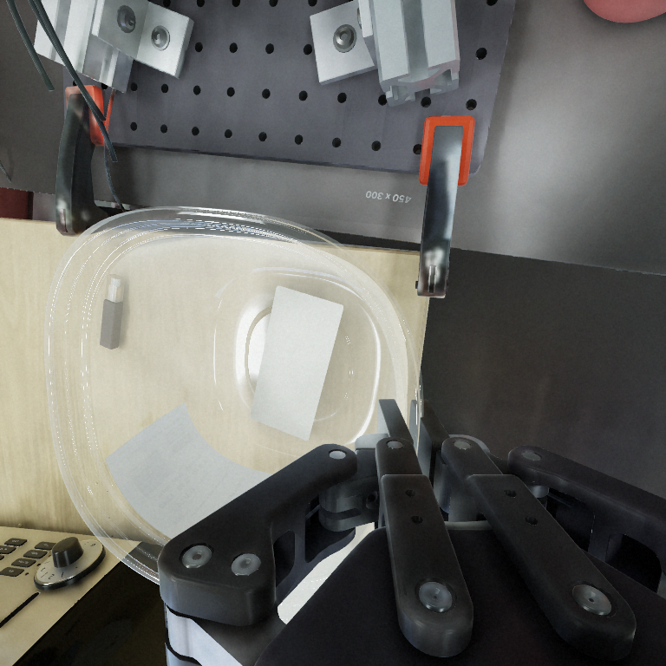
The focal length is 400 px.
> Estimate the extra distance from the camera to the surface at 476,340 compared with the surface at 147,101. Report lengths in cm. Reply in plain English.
The range offset of the surface at 476,340 beyond the surface at 147,101 is 69.9 cm.
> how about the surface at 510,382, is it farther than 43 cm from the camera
Yes
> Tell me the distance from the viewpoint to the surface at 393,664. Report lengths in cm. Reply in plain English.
The camera is separated from the surface at 393,664 by 6.0 cm.
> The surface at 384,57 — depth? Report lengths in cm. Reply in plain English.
The z-distance from the camera to the surface at 384,57 is 19.6 cm.
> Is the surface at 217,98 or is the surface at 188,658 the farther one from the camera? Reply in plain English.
Out of the surface at 217,98 and the surface at 188,658, the one further from the camera is the surface at 217,98.
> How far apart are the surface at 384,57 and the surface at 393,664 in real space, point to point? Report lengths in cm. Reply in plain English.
The real-world distance between the surface at 384,57 and the surface at 393,664 is approximately 23.1 cm.
